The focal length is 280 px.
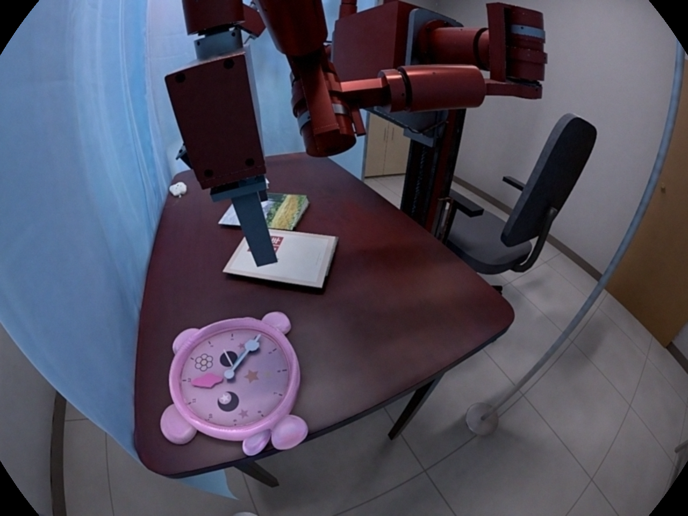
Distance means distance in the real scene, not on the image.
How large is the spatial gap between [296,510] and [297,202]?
0.970 m

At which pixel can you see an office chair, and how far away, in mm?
(487, 255), 1018 mm

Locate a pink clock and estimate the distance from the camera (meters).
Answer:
[259, 373], 0.310 meters

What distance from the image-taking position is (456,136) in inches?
29.69

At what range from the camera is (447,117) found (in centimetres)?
66.4

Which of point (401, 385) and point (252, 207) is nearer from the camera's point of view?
point (252, 207)

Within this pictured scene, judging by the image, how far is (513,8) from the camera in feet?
0.703

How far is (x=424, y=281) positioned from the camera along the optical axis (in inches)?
18.88

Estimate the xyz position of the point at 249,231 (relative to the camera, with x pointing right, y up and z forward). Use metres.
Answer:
(-0.077, 0.021, 0.215)

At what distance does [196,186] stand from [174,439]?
77.8 centimetres

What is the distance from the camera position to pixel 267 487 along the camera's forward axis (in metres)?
0.689

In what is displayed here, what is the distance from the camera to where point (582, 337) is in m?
1.221

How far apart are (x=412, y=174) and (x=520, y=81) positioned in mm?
593

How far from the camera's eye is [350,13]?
0.703 m

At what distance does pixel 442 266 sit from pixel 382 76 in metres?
0.364

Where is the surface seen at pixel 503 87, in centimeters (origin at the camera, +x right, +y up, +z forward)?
(22.7, 24.3, 29.4)

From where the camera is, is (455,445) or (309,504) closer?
(309,504)

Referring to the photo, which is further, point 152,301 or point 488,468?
point 488,468

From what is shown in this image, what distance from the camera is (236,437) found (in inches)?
9.36
